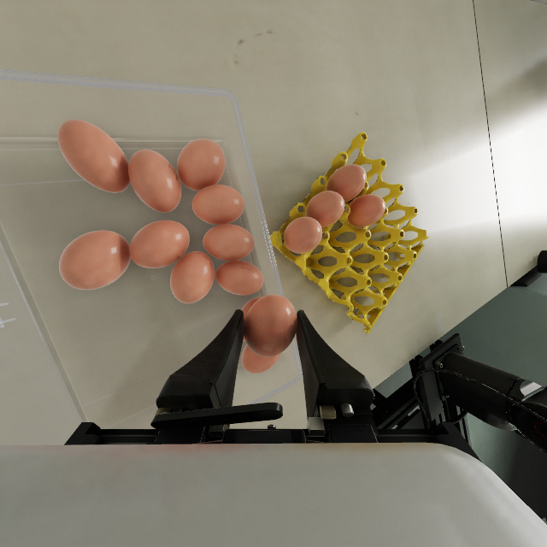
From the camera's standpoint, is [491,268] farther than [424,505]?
Yes

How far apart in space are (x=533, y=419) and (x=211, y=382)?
43.4 centimetres

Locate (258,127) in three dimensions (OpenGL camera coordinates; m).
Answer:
(-0.021, 0.200, -0.229)

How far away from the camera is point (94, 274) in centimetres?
14.3

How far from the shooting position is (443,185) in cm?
35.8

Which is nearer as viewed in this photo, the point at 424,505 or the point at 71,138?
the point at 424,505

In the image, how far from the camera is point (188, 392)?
0.068 m

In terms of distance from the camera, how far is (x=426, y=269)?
0.354m

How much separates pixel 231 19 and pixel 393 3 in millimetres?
316

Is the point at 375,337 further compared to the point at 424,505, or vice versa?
the point at 375,337

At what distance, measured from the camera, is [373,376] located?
1.047ft

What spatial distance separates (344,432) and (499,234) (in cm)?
69.5

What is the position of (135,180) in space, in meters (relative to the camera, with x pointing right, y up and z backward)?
(-0.126, 0.084, -0.152)

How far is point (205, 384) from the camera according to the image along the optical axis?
0.232 feet

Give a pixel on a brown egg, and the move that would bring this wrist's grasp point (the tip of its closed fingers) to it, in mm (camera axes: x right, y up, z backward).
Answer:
(261, 332), offset (-5, -3, 24)

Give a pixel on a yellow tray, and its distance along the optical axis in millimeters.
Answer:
[348, 297], 245 millimeters

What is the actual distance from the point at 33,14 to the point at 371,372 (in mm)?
618

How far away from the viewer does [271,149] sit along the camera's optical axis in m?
0.236

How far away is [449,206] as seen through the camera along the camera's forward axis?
36.8cm
